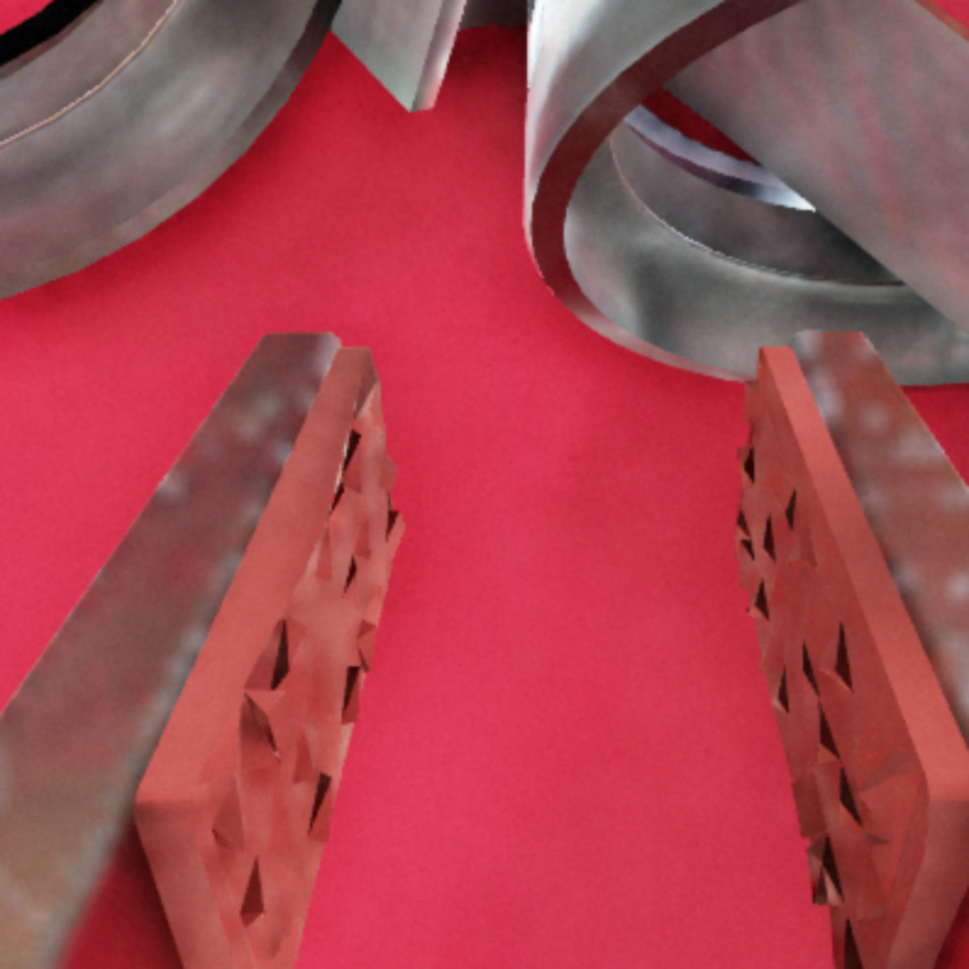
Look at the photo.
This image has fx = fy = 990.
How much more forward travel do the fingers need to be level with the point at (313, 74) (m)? 0.05 metres
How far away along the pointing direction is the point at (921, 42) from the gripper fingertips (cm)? 4 centimetres
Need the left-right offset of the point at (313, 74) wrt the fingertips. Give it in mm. Left by 26 millimetres
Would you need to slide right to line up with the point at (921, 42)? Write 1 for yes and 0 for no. 1
